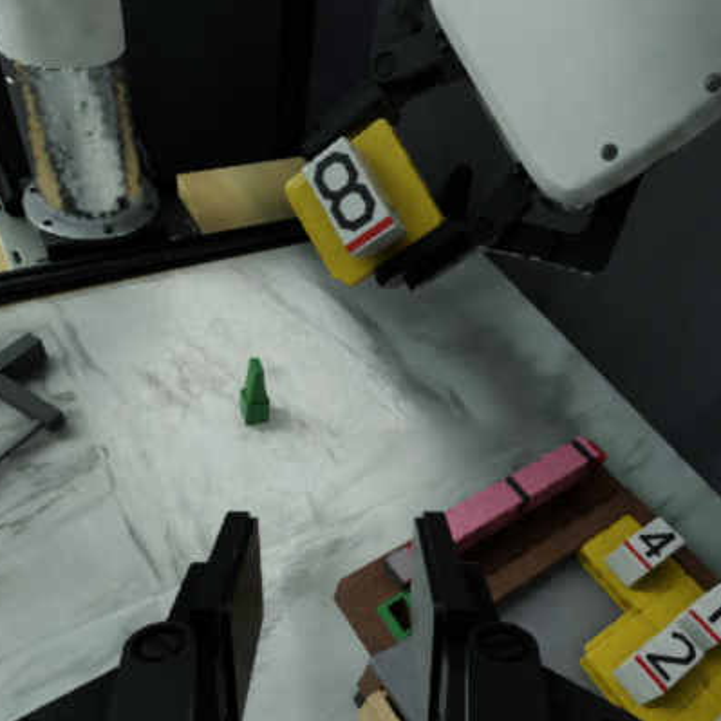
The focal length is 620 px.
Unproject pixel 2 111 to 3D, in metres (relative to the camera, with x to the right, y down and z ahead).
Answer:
(-0.392, -0.264, 0.706)

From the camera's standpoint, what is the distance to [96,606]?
382 millimetres

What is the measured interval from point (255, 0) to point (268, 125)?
0.491ft

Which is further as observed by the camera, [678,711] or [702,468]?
[702,468]

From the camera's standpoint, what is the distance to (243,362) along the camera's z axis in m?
0.55

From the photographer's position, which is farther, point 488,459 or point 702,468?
point 702,468

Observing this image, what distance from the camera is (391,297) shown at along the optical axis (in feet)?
2.14

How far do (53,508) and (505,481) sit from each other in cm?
31.3

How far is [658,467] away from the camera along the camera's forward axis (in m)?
0.55

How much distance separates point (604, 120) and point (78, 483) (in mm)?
404

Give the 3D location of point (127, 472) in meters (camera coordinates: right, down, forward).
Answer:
(-0.177, 0.089, 0.455)

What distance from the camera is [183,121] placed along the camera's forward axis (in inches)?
32.23

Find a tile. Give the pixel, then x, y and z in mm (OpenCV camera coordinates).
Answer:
(349, 217), at (-4, -50, 238)

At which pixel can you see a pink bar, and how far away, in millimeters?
[479, 510], 348 millimeters

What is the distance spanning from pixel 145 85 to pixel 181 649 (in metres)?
0.79

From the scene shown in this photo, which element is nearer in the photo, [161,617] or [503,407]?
[161,617]

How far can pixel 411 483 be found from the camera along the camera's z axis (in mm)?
492

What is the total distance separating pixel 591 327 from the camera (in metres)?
0.66

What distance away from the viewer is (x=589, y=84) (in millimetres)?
219
